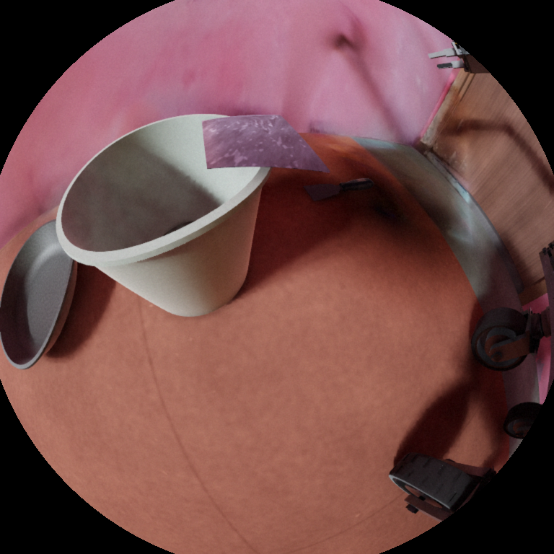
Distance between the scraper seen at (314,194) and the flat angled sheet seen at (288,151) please Just about 0.281 metres.
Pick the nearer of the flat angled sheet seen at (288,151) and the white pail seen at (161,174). Closer: the flat angled sheet
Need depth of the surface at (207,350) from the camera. Somewhere near 0.250 metres.
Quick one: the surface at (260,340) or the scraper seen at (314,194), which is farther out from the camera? That would be the scraper seen at (314,194).
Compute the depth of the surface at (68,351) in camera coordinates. 0.199 metres, roughly.
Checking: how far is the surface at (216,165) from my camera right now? Approximately 0.110 metres.
